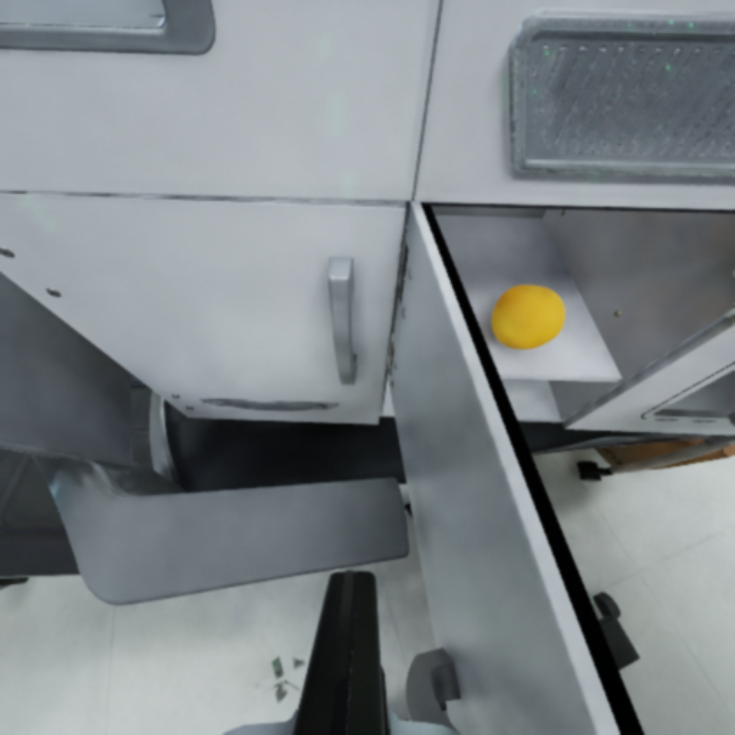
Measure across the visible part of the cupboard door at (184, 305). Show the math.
Real span ≈ 25.1 cm
Endpoints: (37, 300), (391, 313)
Apparent span = √((391 − 37)² + (313 − 300)²) = 354 px
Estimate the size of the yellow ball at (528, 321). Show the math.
Real span ≈ 6.0 cm
Endpoints: (528, 286), (528, 348)
Apparent span = 348 − 286 = 62 px
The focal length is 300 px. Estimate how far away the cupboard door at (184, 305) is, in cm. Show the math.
Distance = focal length × real span / apparent span = 300 × 25.1 / 354 = 21.3 cm
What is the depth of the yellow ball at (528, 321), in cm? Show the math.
Distance = focal length × real span / apparent span = 300 × 6.0 / 62 = 29.0 cm
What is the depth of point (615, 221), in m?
0.314
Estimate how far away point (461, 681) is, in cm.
14.4
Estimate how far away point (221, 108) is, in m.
0.116
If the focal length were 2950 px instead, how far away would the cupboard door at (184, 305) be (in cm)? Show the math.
Distance = focal length × real span / apparent span = 2950 × 25.1 / 354 = 209.2 cm
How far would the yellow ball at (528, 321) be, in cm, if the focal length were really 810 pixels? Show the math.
Distance = focal length × real span / apparent span = 810 × 6.0 / 62 = 78.4 cm
